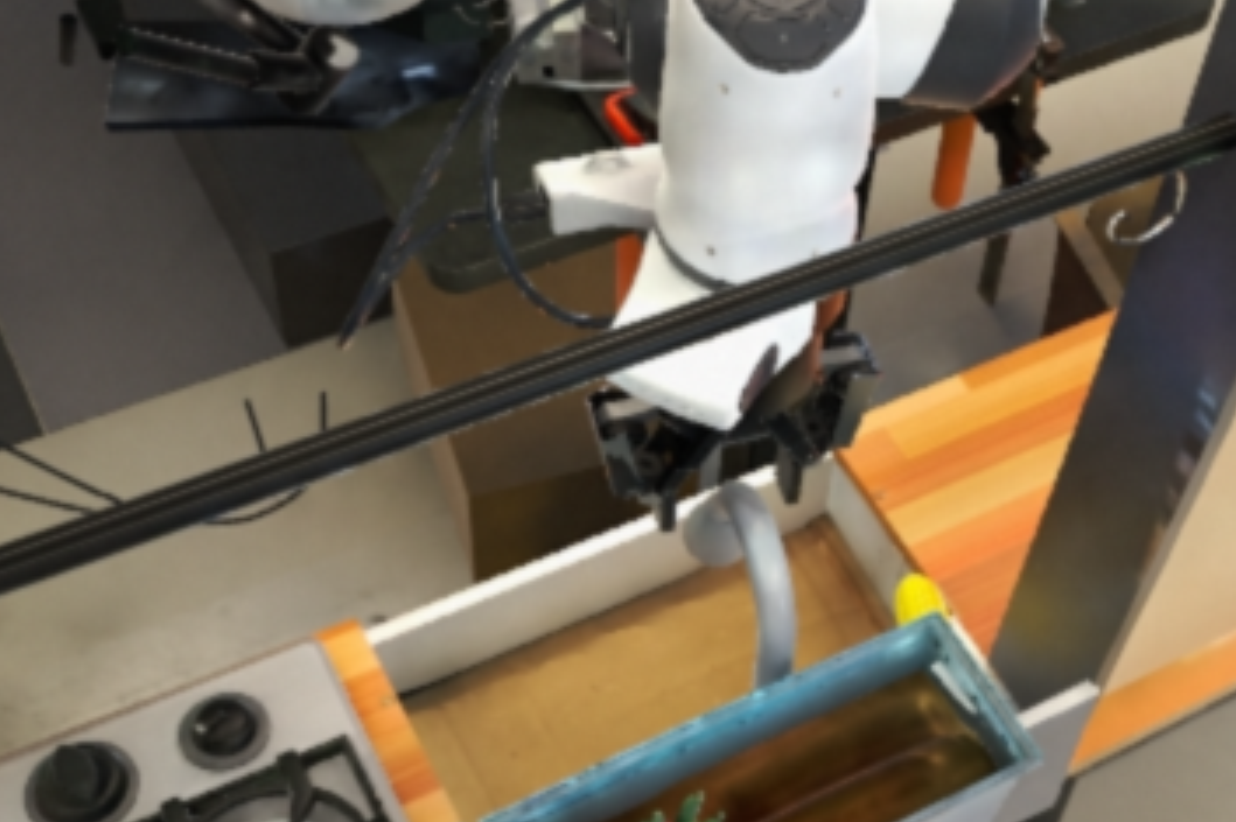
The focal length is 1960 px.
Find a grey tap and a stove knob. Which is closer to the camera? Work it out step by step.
Grey tap: at (737, 519), depth ≈ 98.2 cm
Stove knob: at (225, 736), depth ≈ 108.5 cm
Compare the depths: 98.2 < 108.5
Closer: grey tap
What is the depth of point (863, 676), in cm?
100.8
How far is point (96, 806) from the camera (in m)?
1.05
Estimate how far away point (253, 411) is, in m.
1.94
